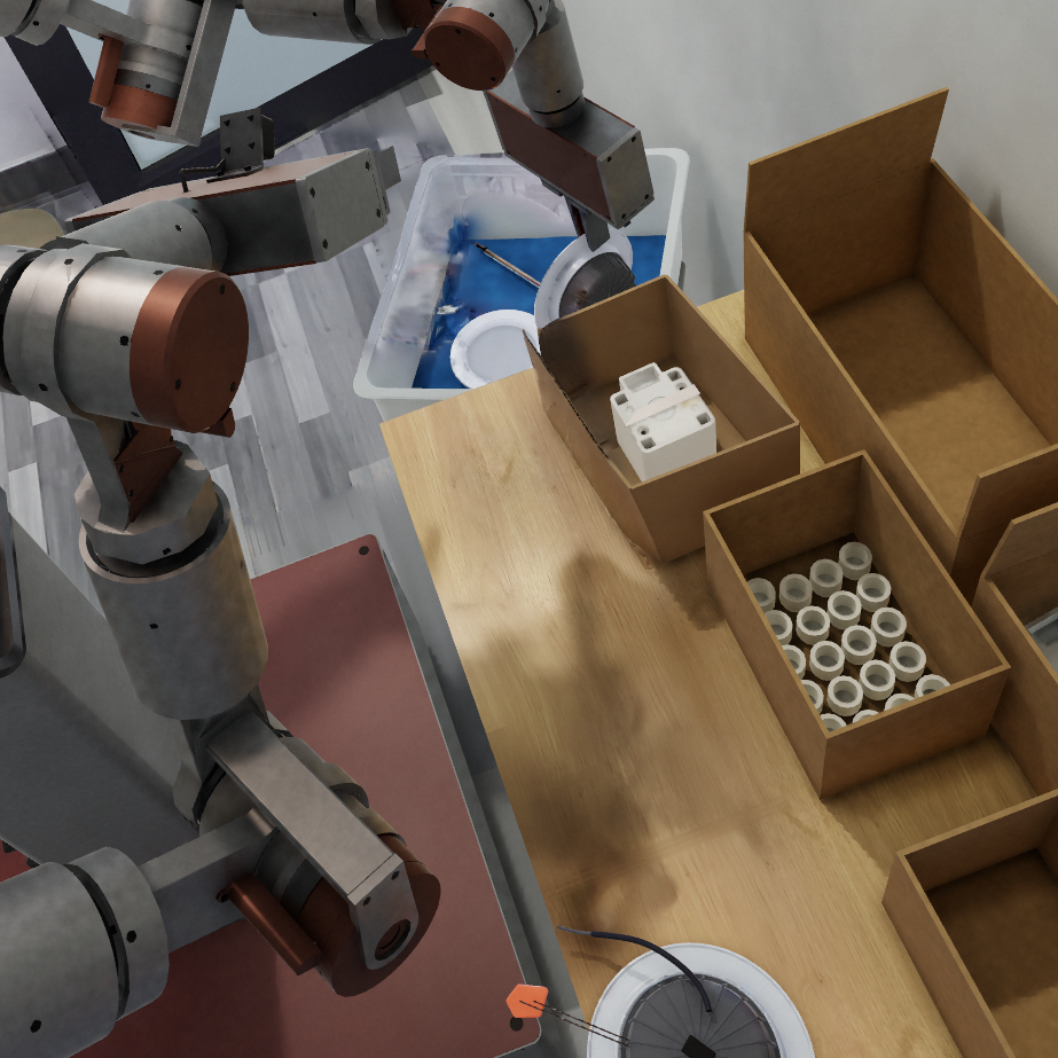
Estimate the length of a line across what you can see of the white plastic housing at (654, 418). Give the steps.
Actual span ≈ 7.1 cm
Edge pixels: (616, 434), (702, 400)
Span in the image = √((702 - 616)² + (434 - 400)²) = 92 px
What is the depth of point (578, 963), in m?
0.757
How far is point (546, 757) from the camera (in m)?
0.836
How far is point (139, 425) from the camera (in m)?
0.557
